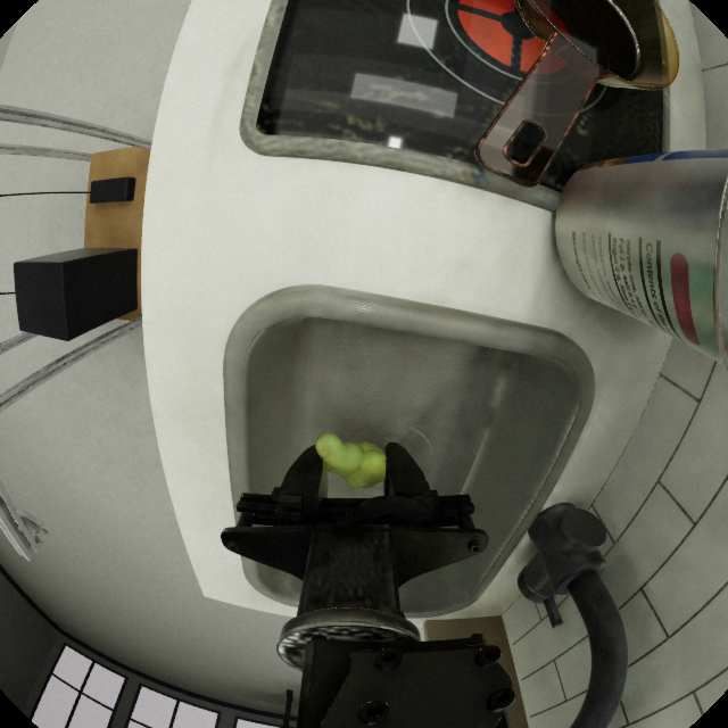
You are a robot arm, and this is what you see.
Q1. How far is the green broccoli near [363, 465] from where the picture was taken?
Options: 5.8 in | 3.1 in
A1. 5.8 in

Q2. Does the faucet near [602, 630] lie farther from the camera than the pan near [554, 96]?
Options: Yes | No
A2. Yes

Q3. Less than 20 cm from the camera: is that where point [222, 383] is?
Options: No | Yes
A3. Yes

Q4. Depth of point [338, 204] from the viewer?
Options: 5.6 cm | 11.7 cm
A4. 11.7 cm

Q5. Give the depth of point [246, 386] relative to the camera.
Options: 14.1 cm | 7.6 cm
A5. 14.1 cm

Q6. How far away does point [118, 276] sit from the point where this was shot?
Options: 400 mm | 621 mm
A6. 621 mm

